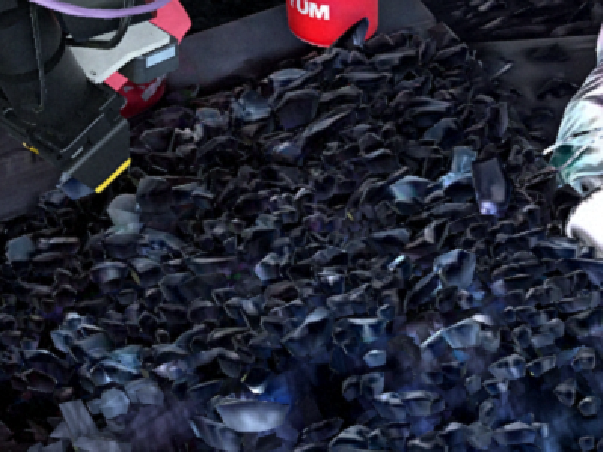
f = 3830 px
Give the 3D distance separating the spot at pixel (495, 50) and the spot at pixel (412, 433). ~0.54 meters
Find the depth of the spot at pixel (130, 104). ~3.04 meters
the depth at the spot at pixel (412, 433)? ~2.75 meters
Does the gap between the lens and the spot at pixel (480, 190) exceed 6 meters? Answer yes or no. no
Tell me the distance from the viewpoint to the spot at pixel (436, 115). ~3.01 meters
